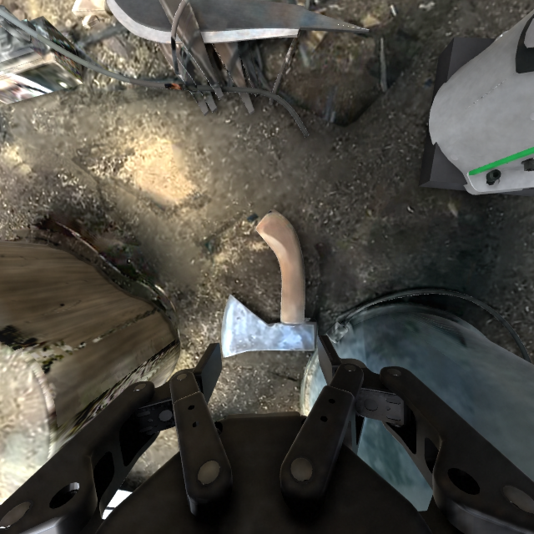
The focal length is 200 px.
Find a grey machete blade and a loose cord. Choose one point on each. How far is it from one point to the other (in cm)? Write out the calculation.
Grey machete blade: pixel (242, 25), depth ≈ 26.5 cm
Loose cord: pixel (175, 62), depth ≈ 25.8 cm
Offset in the image plane ≈ 10.0 cm
Depth offset = 26.5 - 25.8 = 0.7 cm
Total distance = sqrt(offset in the image plane^2 + depth offset^2) = sqrt(10.0^2 + 0.7^2) = 10.0 cm
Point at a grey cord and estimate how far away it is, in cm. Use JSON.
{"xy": [140, 83], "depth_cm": 27.0}
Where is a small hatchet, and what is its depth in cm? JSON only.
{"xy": [254, 335], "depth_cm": 29.3}
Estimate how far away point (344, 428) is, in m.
0.068
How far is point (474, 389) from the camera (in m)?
0.165
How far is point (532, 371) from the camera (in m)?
0.179
